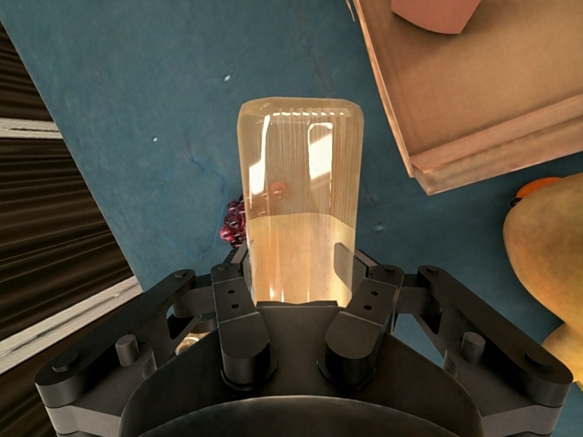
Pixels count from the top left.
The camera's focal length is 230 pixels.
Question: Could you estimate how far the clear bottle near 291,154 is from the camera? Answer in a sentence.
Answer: It's roughly 9.4 cm from the lens.

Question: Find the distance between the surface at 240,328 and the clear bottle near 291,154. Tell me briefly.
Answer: ~6.6 cm

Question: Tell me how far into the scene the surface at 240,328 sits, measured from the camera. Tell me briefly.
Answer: Roughly 6.3 cm.

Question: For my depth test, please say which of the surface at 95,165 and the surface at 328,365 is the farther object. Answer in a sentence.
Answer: The surface at 95,165 is further away.

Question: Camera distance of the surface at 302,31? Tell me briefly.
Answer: Looks like 19.9 cm.

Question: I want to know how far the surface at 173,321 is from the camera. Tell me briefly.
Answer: Depth: 10.5 cm.

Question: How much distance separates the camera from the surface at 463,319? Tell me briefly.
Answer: Looks like 7.7 cm.

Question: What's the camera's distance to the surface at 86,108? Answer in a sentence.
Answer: I'd say 33.0 cm.

